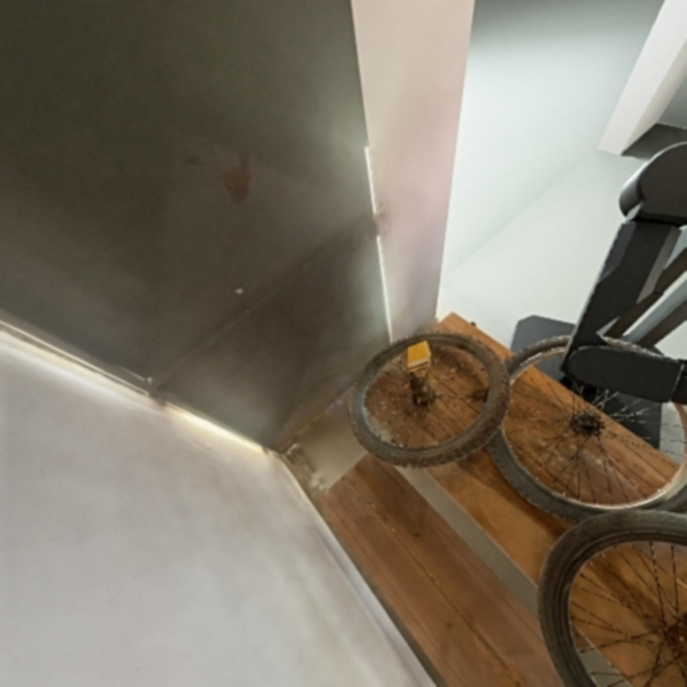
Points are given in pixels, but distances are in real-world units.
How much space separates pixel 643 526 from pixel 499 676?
0.688m

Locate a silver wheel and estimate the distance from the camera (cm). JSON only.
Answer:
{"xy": [676, 486], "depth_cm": 72.0}

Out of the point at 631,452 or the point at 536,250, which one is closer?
the point at 631,452

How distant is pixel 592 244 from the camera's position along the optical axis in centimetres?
206.0

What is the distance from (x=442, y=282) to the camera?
216.8 cm

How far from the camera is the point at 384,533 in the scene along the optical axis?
3.874ft

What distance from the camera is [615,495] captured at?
82.0 cm

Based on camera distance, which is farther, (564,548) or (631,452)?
(631,452)

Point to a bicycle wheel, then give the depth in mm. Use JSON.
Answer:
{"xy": [561, 566], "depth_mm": 714}

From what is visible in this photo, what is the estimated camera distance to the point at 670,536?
2.117 feet

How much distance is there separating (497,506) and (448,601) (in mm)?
456

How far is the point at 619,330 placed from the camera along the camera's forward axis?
104.6 centimetres

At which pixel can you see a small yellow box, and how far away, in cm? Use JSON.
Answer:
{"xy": [419, 362], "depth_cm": 100.2}

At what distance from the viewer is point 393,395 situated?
1085mm

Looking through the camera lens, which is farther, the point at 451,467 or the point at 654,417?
the point at 654,417

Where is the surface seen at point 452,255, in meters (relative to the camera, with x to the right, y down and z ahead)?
(0.789, -0.634, 2.266)

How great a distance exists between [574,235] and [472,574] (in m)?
2.168

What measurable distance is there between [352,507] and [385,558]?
0.205 meters

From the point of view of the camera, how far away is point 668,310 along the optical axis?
923 mm

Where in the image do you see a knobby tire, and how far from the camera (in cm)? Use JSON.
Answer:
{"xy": [495, 446], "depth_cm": 89.0}

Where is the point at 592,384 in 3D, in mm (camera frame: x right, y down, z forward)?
(511, 84, 644)
